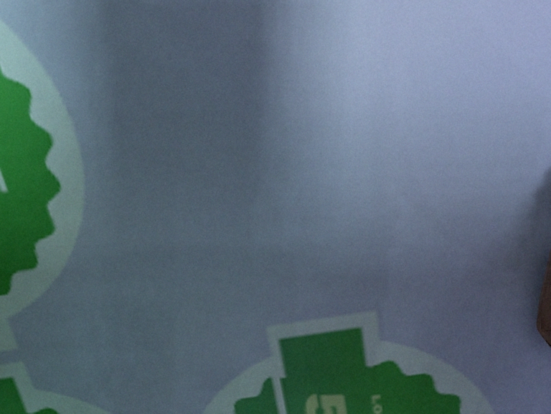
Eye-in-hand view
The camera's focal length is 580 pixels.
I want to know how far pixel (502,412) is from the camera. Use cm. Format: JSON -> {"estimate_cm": 8.9}
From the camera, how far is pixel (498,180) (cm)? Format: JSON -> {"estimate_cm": 7.5}
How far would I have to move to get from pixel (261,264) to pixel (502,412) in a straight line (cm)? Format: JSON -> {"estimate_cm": 4.4}
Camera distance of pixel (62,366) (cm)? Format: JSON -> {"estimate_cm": 8.6}
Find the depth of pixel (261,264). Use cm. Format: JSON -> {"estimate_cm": 8.0}
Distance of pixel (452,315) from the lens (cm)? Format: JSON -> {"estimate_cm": 8.3}
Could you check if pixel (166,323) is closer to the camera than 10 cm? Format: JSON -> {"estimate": true}
